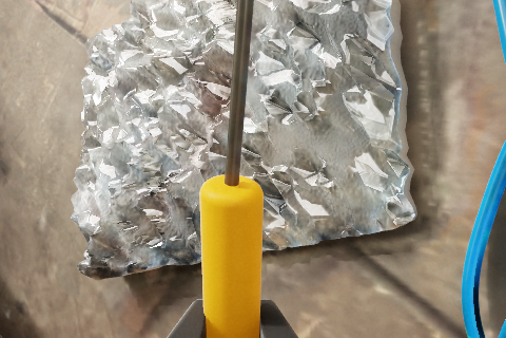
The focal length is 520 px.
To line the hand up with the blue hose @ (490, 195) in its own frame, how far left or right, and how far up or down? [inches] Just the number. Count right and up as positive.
+5.8, -2.5
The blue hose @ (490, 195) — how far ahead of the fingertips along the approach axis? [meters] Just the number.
0.175
